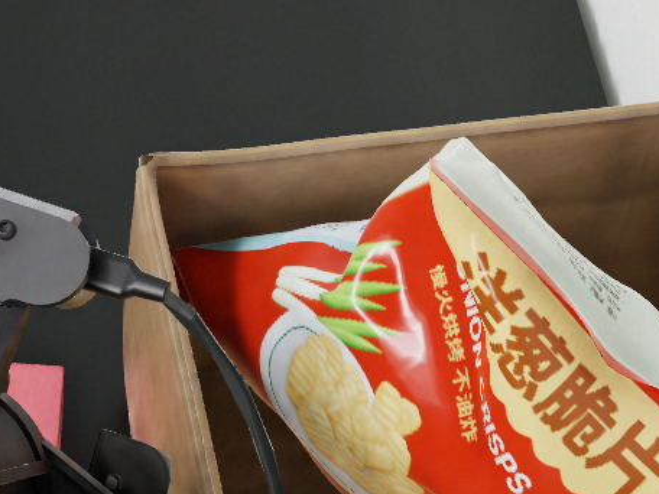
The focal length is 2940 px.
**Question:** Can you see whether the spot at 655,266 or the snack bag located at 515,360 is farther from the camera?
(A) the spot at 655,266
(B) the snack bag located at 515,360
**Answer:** (A) the spot at 655,266

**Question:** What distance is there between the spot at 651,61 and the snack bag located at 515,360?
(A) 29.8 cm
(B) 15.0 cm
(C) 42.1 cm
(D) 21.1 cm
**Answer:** (A) 29.8 cm

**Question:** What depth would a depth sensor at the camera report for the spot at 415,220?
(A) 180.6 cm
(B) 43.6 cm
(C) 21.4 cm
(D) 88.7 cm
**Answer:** (D) 88.7 cm

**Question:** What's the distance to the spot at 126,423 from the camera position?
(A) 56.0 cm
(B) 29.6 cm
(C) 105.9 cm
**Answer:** (C) 105.9 cm

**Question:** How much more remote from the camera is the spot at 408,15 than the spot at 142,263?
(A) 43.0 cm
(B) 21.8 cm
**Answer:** (B) 21.8 cm

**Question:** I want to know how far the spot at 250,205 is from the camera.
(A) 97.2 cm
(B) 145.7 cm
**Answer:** (A) 97.2 cm

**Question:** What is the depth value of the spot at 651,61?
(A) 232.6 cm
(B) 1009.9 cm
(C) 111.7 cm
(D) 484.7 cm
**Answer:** (C) 111.7 cm

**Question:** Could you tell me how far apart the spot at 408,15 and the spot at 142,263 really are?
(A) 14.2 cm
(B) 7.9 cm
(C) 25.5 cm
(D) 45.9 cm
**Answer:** (C) 25.5 cm

